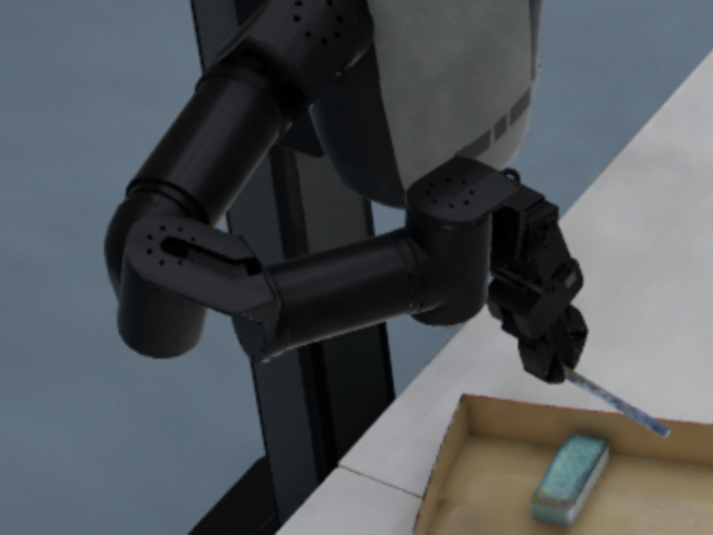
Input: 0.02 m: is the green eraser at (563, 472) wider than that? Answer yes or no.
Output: Yes.
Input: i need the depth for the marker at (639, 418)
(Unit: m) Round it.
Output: 2.7 m.
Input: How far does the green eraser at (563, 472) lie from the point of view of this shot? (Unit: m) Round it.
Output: 2.8 m.
